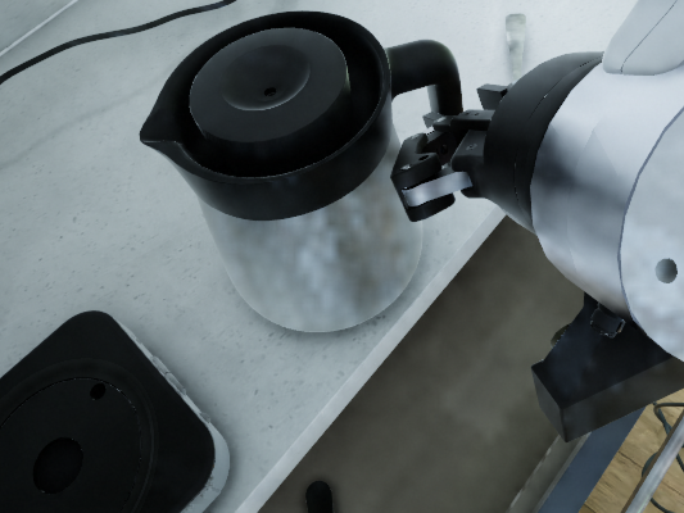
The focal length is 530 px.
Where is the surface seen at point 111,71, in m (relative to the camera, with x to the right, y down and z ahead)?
(-0.272, -0.218, 0.613)

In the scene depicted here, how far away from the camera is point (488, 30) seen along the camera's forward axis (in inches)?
21.28

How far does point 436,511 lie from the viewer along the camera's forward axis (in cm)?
46.6

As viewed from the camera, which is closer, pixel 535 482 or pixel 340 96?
pixel 340 96

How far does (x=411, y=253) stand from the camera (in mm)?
372

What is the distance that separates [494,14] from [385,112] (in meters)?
0.354

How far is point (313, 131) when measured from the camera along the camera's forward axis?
0.268 metres

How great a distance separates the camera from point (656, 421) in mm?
1172

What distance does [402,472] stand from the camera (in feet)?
1.595

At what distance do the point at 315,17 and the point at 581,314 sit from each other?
0.744 feet

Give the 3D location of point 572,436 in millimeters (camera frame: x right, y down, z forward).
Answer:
(94, 74, 219)

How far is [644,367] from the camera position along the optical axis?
0.199 m

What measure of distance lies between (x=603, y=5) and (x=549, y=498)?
0.460 m

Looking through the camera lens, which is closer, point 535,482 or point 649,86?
point 649,86

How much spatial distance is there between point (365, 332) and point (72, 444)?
0.706ft

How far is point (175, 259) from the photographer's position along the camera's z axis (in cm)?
45.7

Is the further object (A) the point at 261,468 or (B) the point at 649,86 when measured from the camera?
(A) the point at 261,468

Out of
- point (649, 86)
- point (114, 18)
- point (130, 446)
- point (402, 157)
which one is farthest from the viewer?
point (114, 18)

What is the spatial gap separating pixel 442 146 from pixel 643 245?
0.187m

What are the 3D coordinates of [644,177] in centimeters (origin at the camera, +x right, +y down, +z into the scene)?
(6.8, -1.8, 12.2)

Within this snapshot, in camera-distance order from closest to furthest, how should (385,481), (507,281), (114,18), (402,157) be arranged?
(402,157) < (385,481) < (507,281) < (114,18)

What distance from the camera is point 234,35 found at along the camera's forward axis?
0.323 metres

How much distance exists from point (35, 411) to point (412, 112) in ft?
1.300
